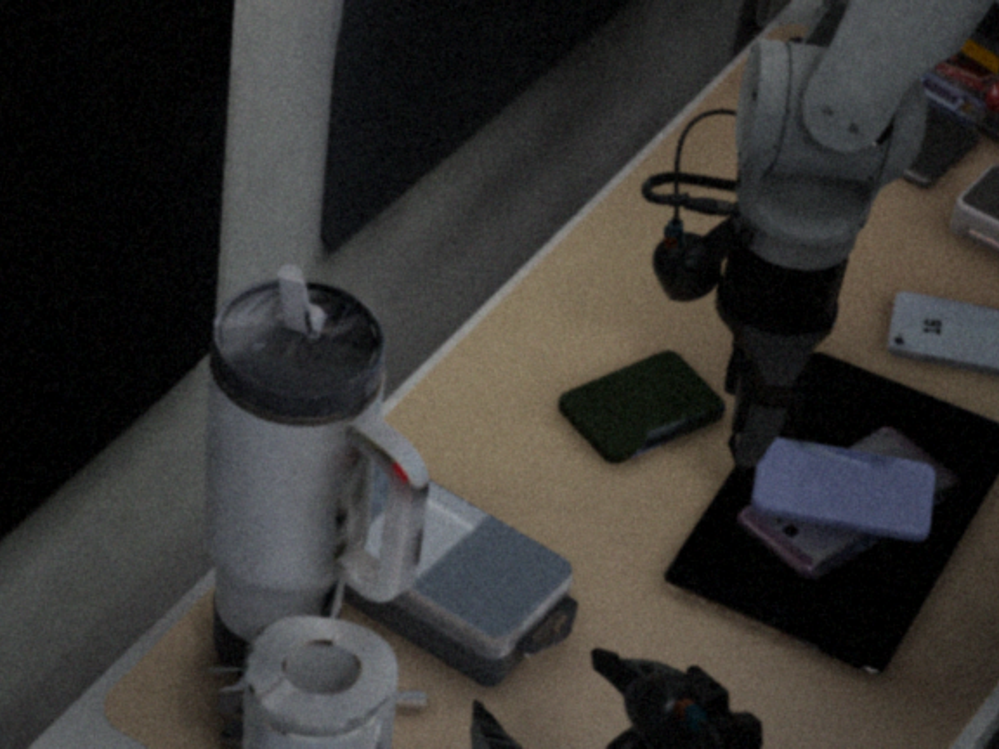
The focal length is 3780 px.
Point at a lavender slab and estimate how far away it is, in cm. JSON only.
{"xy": [802, 465], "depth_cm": 242.3}
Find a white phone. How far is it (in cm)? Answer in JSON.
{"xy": [953, 321], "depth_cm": 255.6}
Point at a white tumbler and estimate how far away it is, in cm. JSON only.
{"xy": [306, 521], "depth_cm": 216.7}
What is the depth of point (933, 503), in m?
2.424
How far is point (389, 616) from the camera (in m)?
2.323
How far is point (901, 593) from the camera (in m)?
2.375
